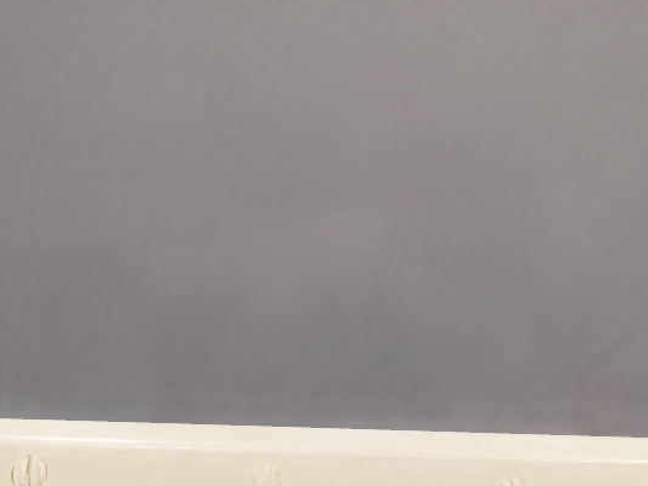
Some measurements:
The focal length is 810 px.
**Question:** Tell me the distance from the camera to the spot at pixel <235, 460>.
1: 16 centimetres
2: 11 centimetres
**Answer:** 1

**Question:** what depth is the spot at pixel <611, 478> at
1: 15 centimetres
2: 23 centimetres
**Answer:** 1

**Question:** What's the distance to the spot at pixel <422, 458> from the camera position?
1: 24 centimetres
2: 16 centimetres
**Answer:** 2

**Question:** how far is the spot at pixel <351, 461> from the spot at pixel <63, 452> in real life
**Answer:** 6 centimetres

